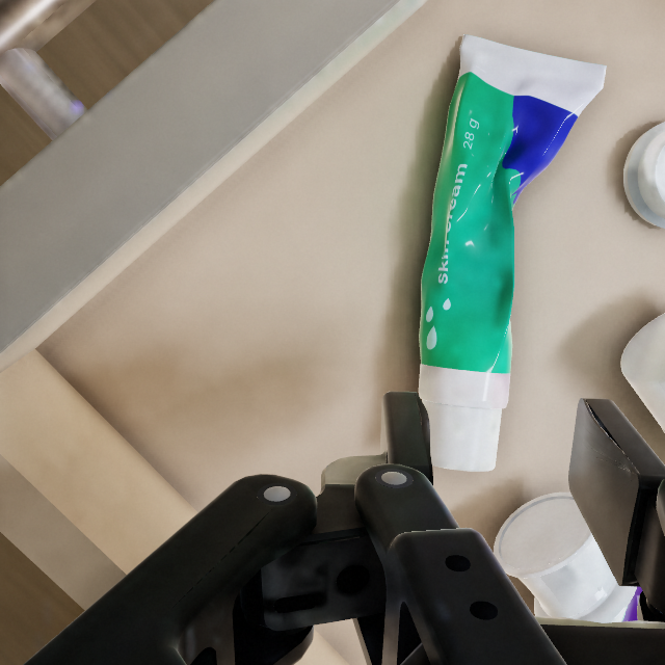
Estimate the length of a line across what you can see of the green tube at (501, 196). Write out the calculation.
Actual span ≈ 9.8 cm
Opposite edges: (455, 405), (534, 52)
Apparent span = √((534 - 455)² + (405 - 52)²) = 362 px
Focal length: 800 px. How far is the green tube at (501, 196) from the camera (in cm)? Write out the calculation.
Depth = focal length × actual span / apparent span = 800 × 9.8 / 362 = 21.7 cm
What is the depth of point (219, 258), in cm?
22.1
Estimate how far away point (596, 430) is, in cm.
15.3
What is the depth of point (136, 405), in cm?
22.2
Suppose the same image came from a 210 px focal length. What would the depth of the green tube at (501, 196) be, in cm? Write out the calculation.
Depth = focal length × actual span / apparent span = 210 × 9.8 / 362 = 5.7 cm
